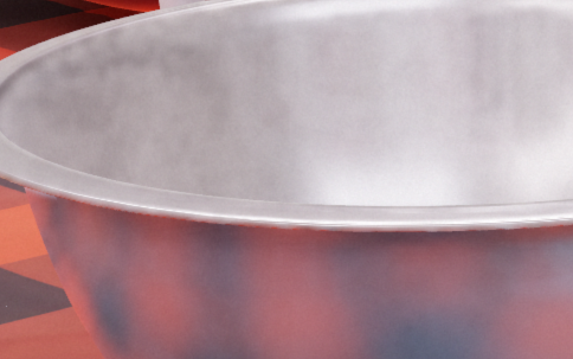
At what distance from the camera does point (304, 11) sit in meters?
0.97

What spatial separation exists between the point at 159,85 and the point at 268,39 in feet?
0.09

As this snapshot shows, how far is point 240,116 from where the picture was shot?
961mm

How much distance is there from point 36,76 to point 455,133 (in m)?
0.10

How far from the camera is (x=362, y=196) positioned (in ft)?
3.18

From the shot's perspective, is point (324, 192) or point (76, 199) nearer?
point (76, 199)

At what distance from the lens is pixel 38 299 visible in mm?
1032

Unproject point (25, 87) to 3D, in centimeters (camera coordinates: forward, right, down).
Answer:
(91.1, -5.0, -1.8)

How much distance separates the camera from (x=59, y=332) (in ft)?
3.30

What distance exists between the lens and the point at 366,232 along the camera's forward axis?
0.81 m

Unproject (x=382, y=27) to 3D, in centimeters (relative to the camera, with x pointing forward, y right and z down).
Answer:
(97.3, 2.0, -3.1)

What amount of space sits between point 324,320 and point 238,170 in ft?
0.47

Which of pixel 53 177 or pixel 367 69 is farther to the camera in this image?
pixel 367 69

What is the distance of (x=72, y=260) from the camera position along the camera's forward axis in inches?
33.79

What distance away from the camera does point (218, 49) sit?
95.9cm

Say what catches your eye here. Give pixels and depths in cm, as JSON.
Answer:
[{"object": "steel bowl", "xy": [371, 241], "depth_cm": 80.8}]

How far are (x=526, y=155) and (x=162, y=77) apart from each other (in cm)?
7.9

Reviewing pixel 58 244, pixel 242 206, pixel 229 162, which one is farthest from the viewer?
pixel 229 162
